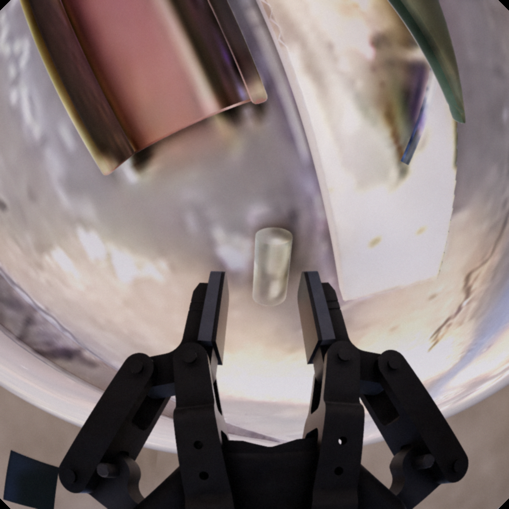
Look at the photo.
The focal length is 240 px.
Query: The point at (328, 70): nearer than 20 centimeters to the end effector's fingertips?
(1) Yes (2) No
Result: 1
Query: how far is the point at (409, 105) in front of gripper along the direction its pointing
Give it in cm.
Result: 0.5 centimeters
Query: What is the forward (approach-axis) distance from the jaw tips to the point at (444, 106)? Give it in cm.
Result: 0.5 centimeters
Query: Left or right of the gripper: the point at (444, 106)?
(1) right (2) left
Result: 1
